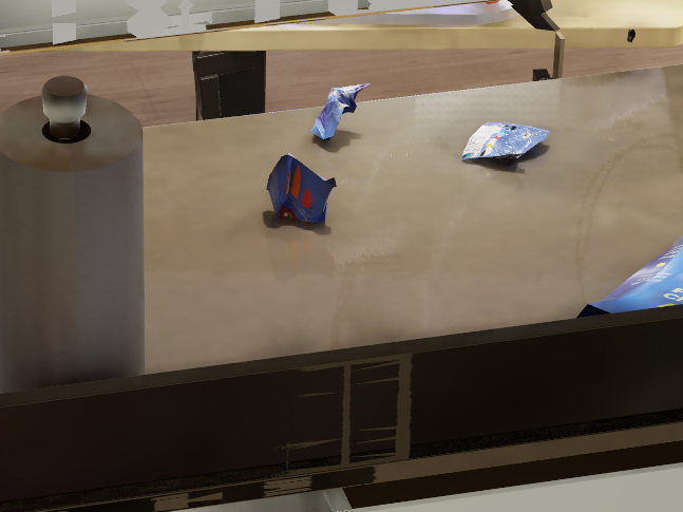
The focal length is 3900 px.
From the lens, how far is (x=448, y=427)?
334.6cm

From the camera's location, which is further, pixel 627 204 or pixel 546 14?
pixel 546 14

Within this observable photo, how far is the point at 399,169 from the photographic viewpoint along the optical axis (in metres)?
3.759

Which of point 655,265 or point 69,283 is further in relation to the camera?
point 655,265

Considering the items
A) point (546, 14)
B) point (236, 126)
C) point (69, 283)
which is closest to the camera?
point (69, 283)

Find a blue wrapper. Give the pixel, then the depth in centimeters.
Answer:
(327, 116), 379.0 centimeters

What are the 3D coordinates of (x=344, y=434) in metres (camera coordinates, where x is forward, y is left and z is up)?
(3.295, -0.003, -0.151)

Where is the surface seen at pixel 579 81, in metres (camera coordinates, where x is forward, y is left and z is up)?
(3.920, -0.238, 0.175)

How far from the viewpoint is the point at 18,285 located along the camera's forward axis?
10.520ft

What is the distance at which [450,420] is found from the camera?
3.343m

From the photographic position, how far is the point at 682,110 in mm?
3873

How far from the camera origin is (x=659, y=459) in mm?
3545

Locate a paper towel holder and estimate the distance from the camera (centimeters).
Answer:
[56,106], 317.0 centimeters

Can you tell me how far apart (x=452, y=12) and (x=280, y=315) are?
2.250 ft

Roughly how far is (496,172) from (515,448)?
474mm

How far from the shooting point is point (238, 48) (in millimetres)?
4110

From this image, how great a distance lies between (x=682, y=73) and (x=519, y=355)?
0.695 meters

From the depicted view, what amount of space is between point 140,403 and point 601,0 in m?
1.102

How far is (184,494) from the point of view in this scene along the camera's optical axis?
3.281 m
